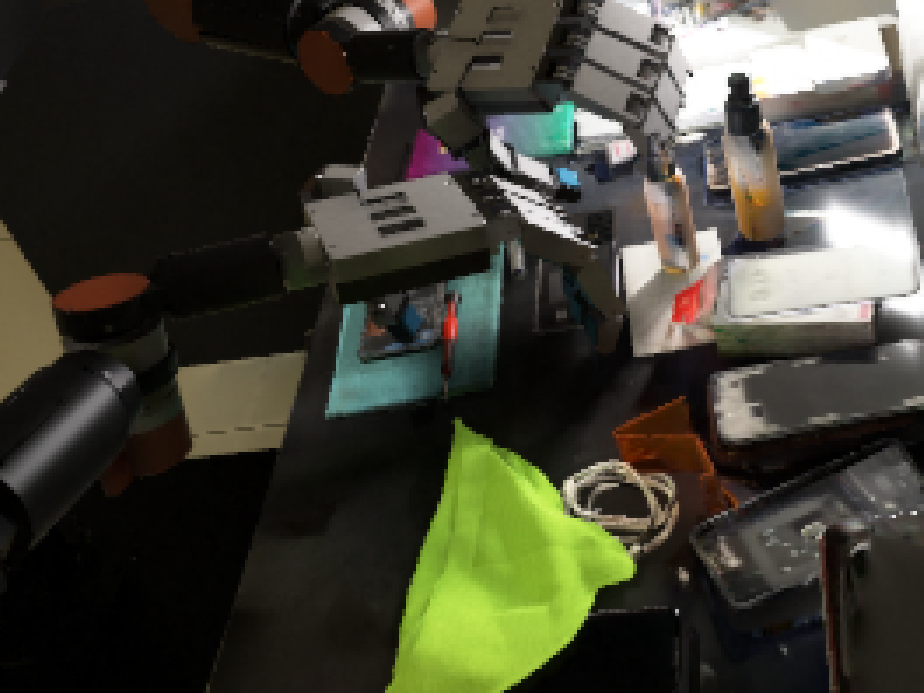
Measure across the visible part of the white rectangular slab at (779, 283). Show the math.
Actual span ≈ 19.5 cm
Edge pixels: (675, 298), (920, 263)
Span in pixels = sqrt((920 - 675)^2 + (298 - 263)^2) = 247 px
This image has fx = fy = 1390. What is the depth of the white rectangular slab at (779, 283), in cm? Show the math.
Distance from the camera = focal length * actual span / span in pixels = 1390 * 19.5 / 247 = 109.7 cm
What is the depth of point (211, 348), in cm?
244.8
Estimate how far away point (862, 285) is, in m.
1.035
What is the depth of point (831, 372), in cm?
99.8
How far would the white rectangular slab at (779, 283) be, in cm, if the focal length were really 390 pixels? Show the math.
Distance from the camera = focal length * actual span / span in pixels = 390 * 19.5 / 247 = 30.8 cm
